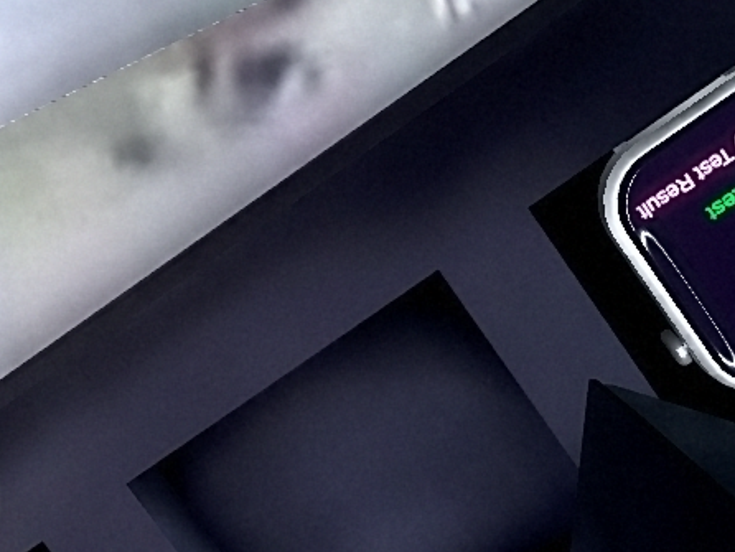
- For this image, determine the depth of the spot at (518,434).
- ~25.8 cm
- The spot at (526,271) is how far from the camera?
- ~23.0 cm
- i need the depth for the spot at (556,290)
- ~23.1 cm
- distance camera the spot at (215,262)
- ~22.7 cm
- Quick check: how far is the spot at (526,271) from the spot at (556,290)?
- ~0.5 cm
